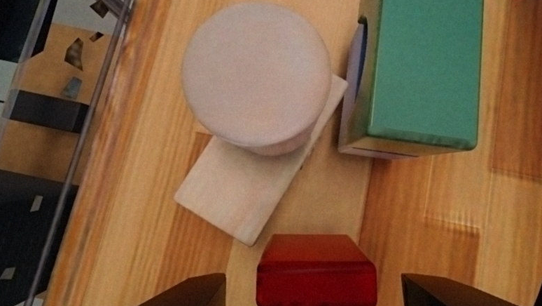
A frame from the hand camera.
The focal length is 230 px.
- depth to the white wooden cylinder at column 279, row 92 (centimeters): 4
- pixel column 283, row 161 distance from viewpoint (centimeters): 7
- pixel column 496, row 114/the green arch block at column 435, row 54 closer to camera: green arch block at column 435, row 54
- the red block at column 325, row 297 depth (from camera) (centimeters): 6
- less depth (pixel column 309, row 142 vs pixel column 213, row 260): pixel column 309, row 142
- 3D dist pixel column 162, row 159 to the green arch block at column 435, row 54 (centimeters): 12
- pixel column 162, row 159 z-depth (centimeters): 12
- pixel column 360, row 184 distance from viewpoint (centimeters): 11
